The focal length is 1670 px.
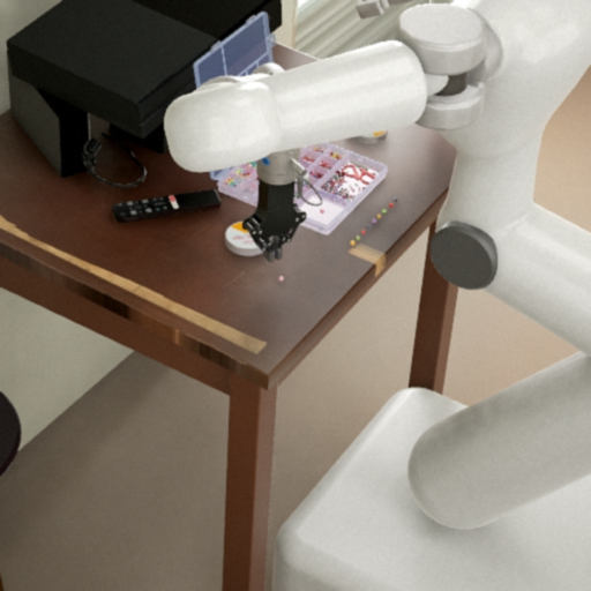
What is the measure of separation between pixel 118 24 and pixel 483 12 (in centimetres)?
72.0

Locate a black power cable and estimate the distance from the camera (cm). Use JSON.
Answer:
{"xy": [88, 157], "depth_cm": 248.6}

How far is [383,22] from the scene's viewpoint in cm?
384.2

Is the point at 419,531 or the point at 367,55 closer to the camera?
the point at 367,55

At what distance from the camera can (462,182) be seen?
2.28 m

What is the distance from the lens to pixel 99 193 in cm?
250.3

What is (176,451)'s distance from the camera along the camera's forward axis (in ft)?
10.40

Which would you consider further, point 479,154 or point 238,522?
point 238,522

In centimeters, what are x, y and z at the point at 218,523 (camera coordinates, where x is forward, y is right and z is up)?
(303.8, -14.0, -41.5)

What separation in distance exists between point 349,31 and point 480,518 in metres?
1.46

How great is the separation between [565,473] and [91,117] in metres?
0.93

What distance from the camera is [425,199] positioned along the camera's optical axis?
99.82 inches

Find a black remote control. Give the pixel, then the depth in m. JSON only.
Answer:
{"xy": [165, 210], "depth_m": 2.455}

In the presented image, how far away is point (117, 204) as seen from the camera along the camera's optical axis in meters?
2.46

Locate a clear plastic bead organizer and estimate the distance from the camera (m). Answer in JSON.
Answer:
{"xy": [341, 208], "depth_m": 2.503}

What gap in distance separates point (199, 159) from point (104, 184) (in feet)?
2.39

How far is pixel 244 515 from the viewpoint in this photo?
8.074ft

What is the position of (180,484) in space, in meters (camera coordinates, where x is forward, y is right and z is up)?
(3.107, -0.214, -0.351)

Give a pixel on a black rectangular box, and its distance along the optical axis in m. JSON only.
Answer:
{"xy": [28, 105], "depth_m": 2.563}

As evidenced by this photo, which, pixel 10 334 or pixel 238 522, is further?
pixel 10 334

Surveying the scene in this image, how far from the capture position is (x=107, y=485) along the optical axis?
3.10 m
